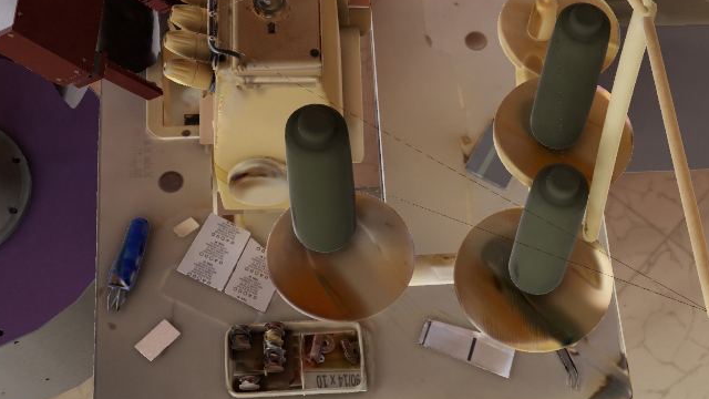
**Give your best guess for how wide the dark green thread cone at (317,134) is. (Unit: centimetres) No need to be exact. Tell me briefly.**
About 5 cm across.

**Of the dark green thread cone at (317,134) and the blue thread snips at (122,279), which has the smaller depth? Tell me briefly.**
It looks like the dark green thread cone is nearer.

